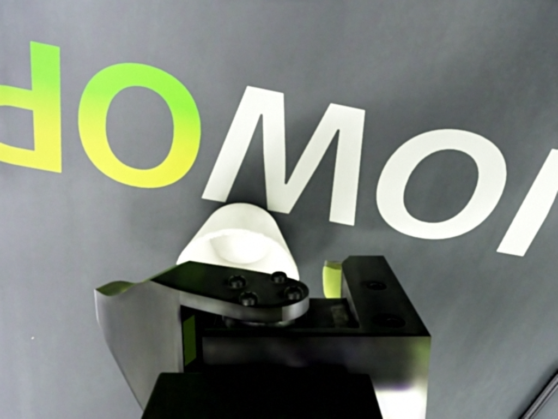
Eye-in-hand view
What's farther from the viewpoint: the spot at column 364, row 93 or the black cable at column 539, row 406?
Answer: black cable at column 539, row 406
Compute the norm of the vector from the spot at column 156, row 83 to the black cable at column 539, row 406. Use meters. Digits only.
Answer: 0.197
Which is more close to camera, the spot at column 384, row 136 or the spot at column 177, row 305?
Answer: spot at column 177, row 305
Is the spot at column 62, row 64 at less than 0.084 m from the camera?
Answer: nope
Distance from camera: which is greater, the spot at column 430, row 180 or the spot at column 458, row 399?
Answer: spot at column 458, row 399
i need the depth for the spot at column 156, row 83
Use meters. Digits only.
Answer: 0.146
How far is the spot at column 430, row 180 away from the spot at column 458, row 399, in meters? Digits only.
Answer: 0.109
